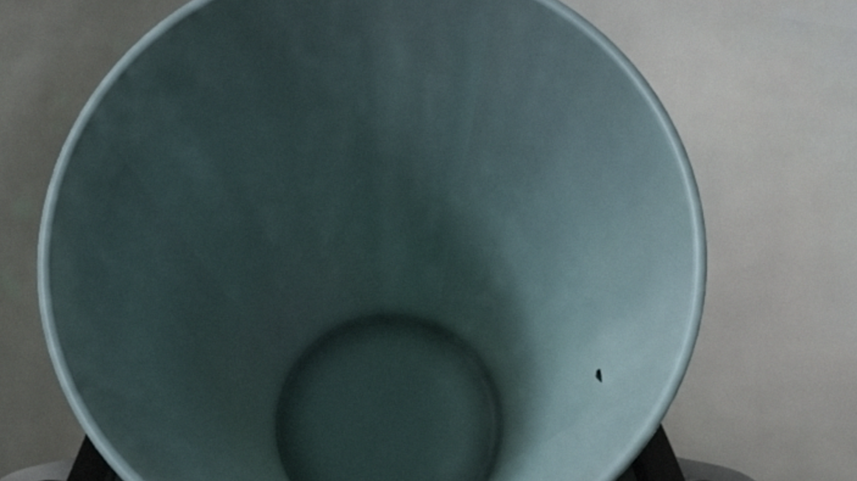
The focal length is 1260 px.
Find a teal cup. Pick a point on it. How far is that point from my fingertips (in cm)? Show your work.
Where the fingertips would meet: pixel (375, 393), depth: about 21.8 cm
Teal cup: pixel (367, 365), depth: about 29.1 cm
Forward = object depth - fingertip depth = 29.1 - 21.8 = 7.3 cm
Right of the fingertips: about -0.2 cm
Down from the fingertips: about 0.2 cm
Straight-line distance = sqrt(forward^2 + right^2 + down^2) = sqrt(7.3^2 + (-0.2)^2 + 0.2^2) = 7.3 cm
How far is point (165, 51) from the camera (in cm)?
18.2
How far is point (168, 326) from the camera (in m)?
0.215
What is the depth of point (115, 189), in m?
0.188
